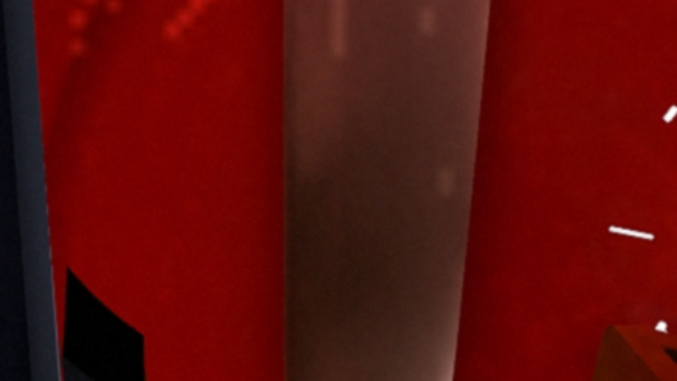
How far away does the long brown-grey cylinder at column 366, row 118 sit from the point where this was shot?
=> 10.4 cm
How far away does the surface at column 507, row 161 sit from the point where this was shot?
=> 13.3 cm
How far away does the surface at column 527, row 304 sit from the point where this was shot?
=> 13.7 cm
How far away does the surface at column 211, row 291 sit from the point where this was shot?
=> 14.5 cm
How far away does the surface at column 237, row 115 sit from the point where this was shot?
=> 13.8 cm
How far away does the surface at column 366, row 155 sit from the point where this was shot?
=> 10.5 cm
